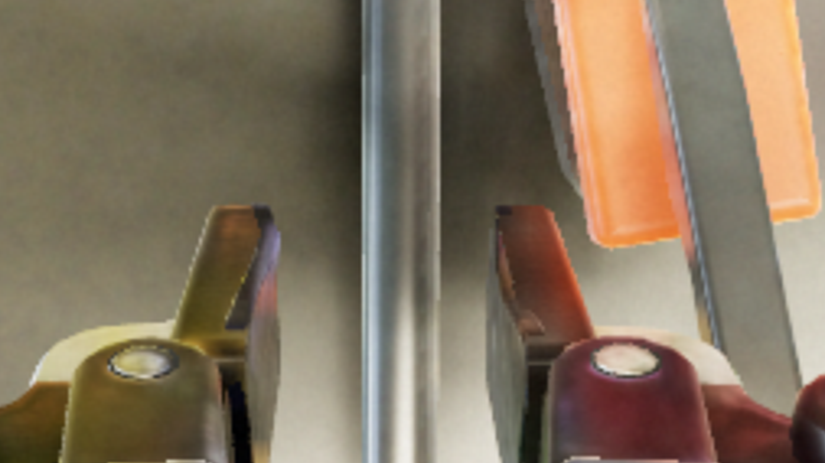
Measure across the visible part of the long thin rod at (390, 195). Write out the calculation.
Actual span ≈ 1.0 cm
Edge pixels: (361, 195), (440, 195)
Apparent span = 440 − 361 = 79 px
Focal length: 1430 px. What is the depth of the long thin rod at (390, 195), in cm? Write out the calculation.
Distance = focal length × actual span / apparent span = 1430 × 1.0 / 79 = 18.1 cm
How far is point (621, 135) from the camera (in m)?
0.165
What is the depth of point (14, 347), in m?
0.194
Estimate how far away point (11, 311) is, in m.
0.193
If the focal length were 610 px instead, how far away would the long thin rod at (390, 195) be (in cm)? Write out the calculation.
Distance = focal length × actual span / apparent span = 610 × 1.0 / 79 = 7.7 cm
